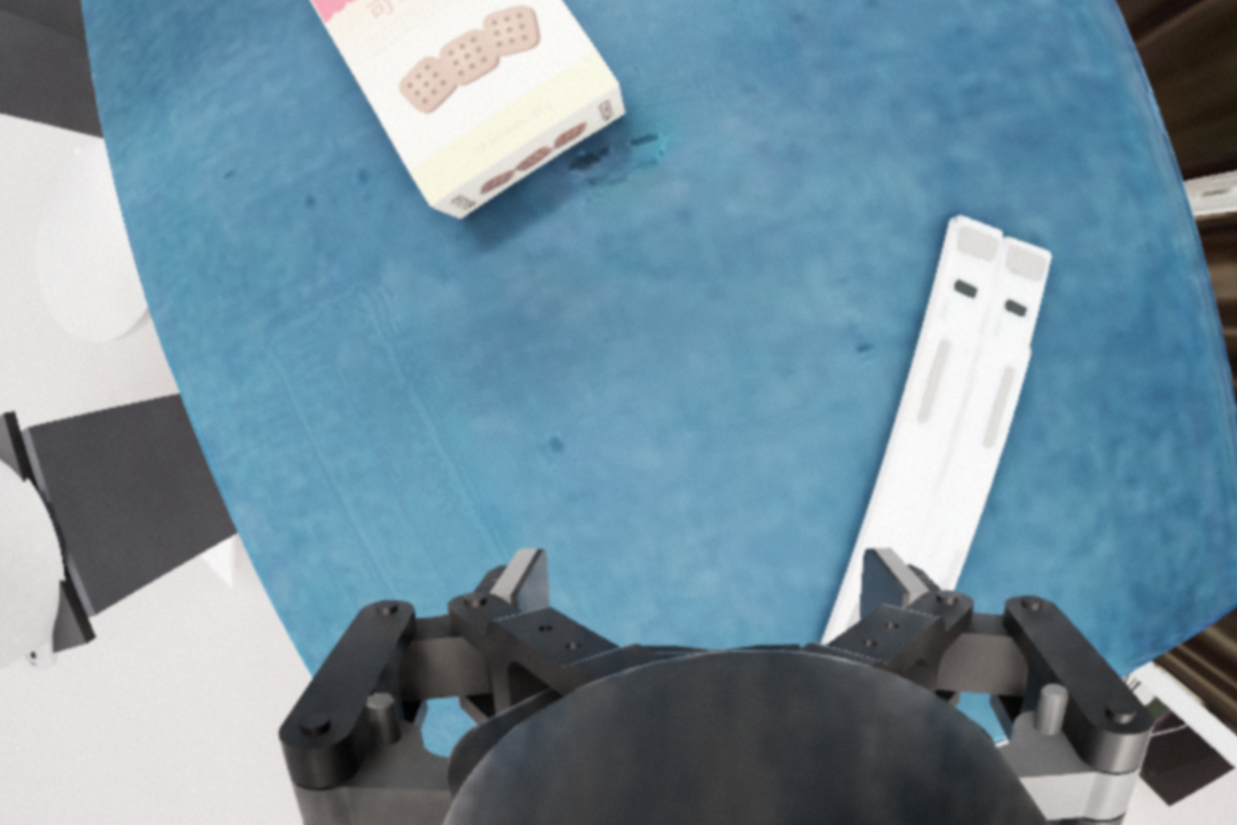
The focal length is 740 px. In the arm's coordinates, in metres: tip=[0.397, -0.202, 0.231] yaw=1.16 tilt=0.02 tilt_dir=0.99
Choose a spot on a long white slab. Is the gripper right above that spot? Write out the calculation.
Long white slab: pixel (974, 427)
Spot straight below the gripper: (687, 455)
Offset right in the image ≈ 0.149 m
Offset up in the image ≈ 0.017 m
Image right, in the arm's axes = (cos(yaw), sin(yaw)) = (cos(1.16), sin(1.16)) = (0.399, 0.917)
Image up, in the arm's axes = (-sin(yaw), cos(yaw)) = (-0.917, 0.399)
Move = offset right × image right + offset up × image up = 0.149 × (0.399, 0.917) + 0.017 × (-0.917, 0.399) = (0.044, 0.143) m
New position = tip + move = (0.397, -0.202) + (0.044, 0.143) = (0.441, -0.059) m
Distance to move = √(0.044² + 0.143²) = 0.150 m
Lined up (within 0.02 m)? 0.150 ≥ 0.02, so no
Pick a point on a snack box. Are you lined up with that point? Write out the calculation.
Snack box: pixel (514, 63)
Spot straight below the gripper: (687, 455)
Offset right in the image ≈ -0.078 m
Offset up in the image ≈ 0.187 m
Image right, in the arm's axes = (cos(yaw), sin(yaw)) = (cos(1.16), sin(1.16)) = (0.399, 0.917)
Image up, in the arm's axes = (-sin(yaw), cos(yaw)) = (-0.917, 0.399)
Move = offset right × image right + offset up × image up = -0.078 × (0.399, 0.917) + 0.187 × (-0.917, 0.399) = (-0.203, 0.003) m
New position = tip + move = (0.397, -0.202) + (-0.203, 0.003) = (0.194, -0.199) m
Distance to move = √((-0.203)² + 0.003²) = 0.203 m
Lined up (within 0.02 m)? 0.203 ≥ 0.02, so no
